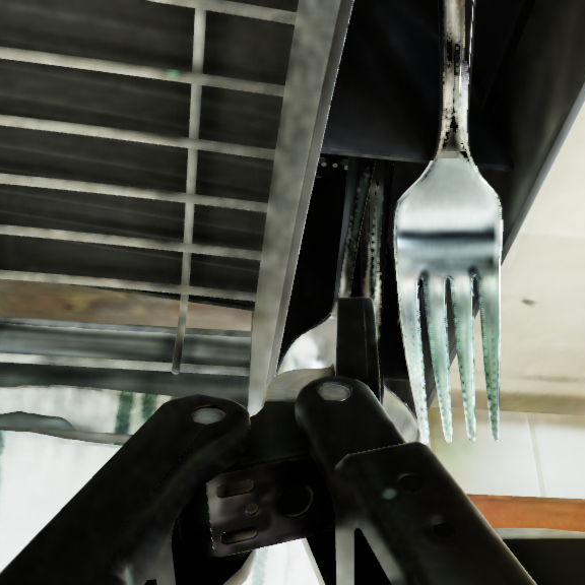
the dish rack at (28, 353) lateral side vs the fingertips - Left
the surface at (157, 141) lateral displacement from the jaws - Left 0.10 metres
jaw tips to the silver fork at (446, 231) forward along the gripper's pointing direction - 0.04 metres
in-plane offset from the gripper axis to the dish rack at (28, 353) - Left 0.17 metres and down 0.10 metres
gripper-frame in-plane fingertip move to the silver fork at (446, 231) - Left 0.00 metres and up 0.01 metres
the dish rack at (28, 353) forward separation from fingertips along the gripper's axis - 0.18 metres
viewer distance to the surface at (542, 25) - 0.18 metres
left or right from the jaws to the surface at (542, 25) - Right
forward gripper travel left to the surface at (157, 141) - 0.15 metres
